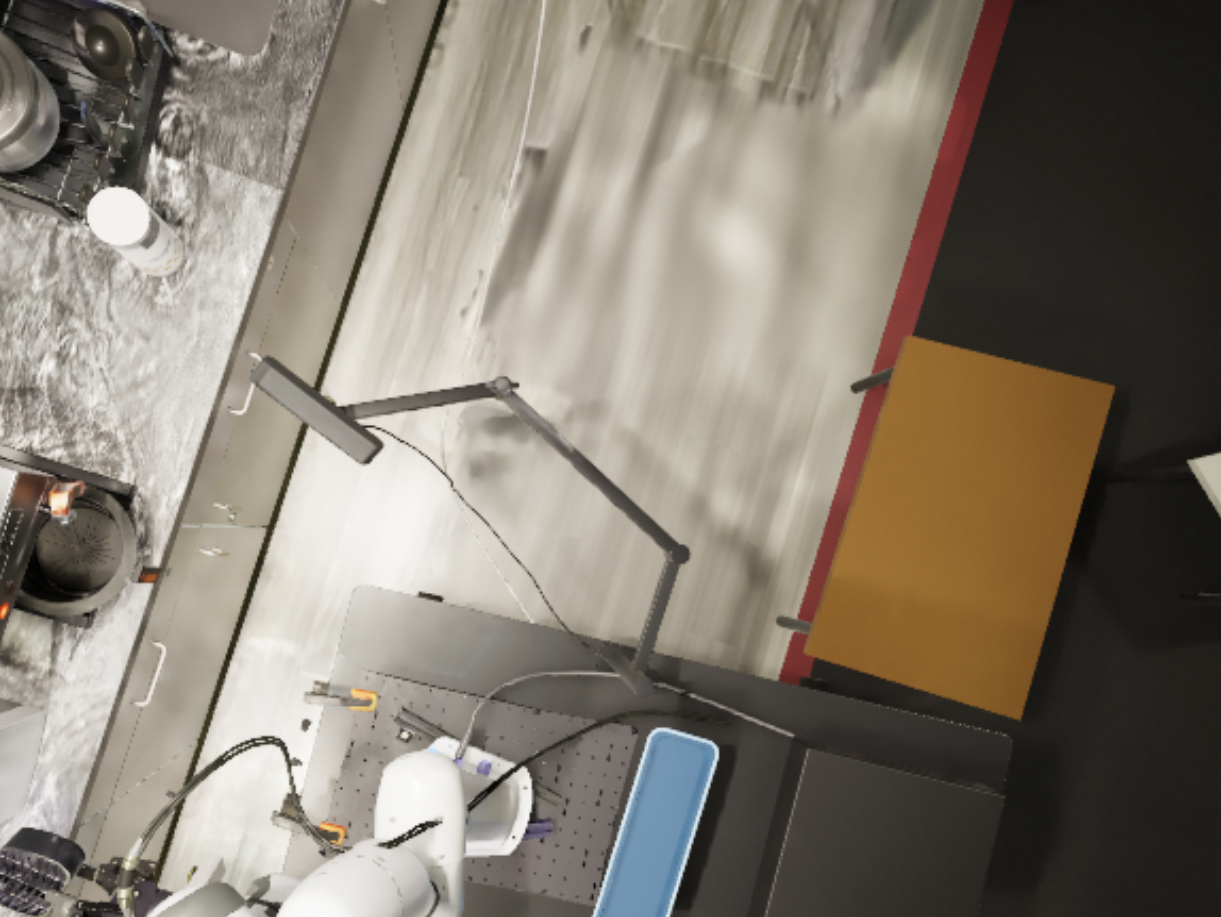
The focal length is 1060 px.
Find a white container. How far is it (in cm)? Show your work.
Position in the image: (118, 207)
Endpoints: (118, 250), (155, 213)
Apparent size = sqrt((155 - 118)**2 + (250 - 213)**2) = 52 px
True size ~ 6.9 cm
Distance from the camera = focal length * true size / apparent size = 1060 * 6.9 / 52 = 140.7 cm
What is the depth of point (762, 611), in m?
2.58
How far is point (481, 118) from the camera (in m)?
2.44
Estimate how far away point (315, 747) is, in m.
1.67
